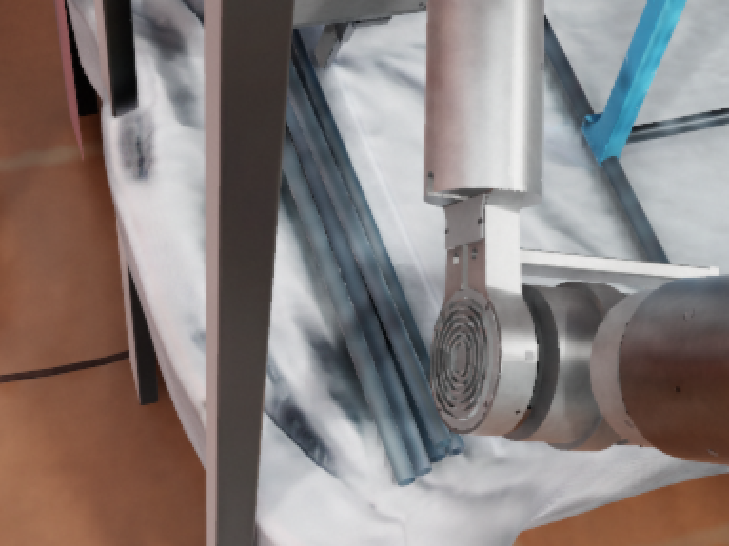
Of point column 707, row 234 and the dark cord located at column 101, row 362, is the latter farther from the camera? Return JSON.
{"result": true}
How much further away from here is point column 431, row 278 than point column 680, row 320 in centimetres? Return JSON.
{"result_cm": 38.3}
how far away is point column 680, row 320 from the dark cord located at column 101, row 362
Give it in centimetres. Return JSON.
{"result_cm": 91.1}
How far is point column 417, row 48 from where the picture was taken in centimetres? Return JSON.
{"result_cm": 106.0}
